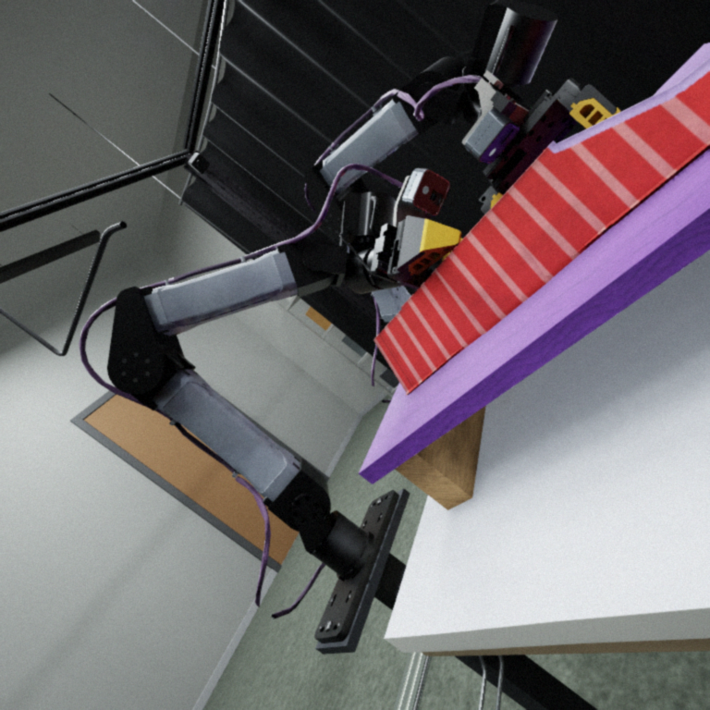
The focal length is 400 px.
> So how far is the surface at (410, 450) from the shirt at pixel (609, 150)?
298 millimetres
> Is the shirt at pixel (609, 150) nearer to the camera than the board at pixel (428, 451), or the other way round?
The shirt
> I want to know how far the surface at (263, 576) is from the camera.
487 millimetres
> Distance of the surface at (606, 79) relative to the board at pixel (428, 451)?
1521 millimetres
> I want to know how far the surface at (386, 463) is from the surface at (407, 395).
103 millimetres
> distance camera the surface at (411, 537)
1852 millimetres
> what depth is the surface at (632, 94) at
1299 millimetres
> Measure the straight-line distance from the surface at (411, 537) to the surface at (632, 94).
1898 millimetres
